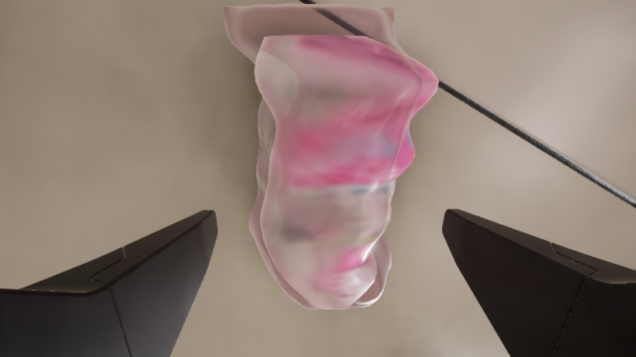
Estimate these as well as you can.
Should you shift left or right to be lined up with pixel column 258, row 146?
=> Left
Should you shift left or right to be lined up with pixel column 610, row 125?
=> Right
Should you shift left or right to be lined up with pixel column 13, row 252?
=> Left
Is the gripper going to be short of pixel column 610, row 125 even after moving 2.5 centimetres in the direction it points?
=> Yes
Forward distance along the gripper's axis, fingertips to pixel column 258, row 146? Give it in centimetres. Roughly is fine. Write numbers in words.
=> Five centimetres
